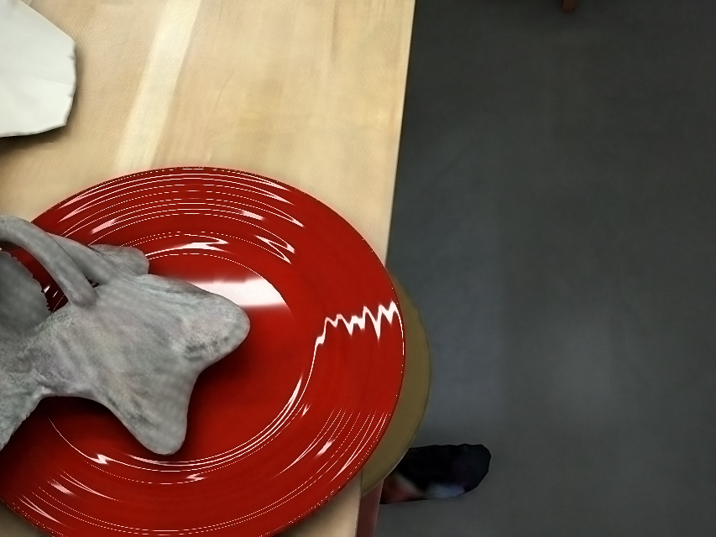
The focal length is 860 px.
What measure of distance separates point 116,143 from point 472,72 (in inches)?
62.85

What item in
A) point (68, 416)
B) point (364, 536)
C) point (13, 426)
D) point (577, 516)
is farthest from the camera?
point (577, 516)

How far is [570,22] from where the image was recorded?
7.261 feet

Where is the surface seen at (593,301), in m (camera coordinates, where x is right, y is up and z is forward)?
(0.484, -0.068, 1.780)

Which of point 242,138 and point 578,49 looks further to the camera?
point 578,49

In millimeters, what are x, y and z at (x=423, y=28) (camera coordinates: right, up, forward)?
(163, 601, 2153)

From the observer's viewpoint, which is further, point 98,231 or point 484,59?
point 484,59

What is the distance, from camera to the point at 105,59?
647 millimetres

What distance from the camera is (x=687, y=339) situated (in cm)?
175.4

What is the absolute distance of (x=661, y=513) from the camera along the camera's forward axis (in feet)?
5.11

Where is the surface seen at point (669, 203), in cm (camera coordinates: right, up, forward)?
(69.2, 14.5, 193.3)

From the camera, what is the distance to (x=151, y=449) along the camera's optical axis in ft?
1.55

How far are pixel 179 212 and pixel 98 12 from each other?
213mm

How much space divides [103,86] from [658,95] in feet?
5.77

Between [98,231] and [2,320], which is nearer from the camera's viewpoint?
[2,320]

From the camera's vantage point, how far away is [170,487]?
47.3 centimetres

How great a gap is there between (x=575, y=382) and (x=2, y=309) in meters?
1.37

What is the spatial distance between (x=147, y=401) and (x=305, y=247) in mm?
147

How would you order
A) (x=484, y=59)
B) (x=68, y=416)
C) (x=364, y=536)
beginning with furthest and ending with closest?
(x=484, y=59)
(x=364, y=536)
(x=68, y=416)

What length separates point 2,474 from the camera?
45.7 centimetres

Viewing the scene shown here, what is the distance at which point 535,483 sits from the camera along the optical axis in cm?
156.5

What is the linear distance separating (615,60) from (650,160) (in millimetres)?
314

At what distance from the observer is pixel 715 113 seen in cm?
209.1
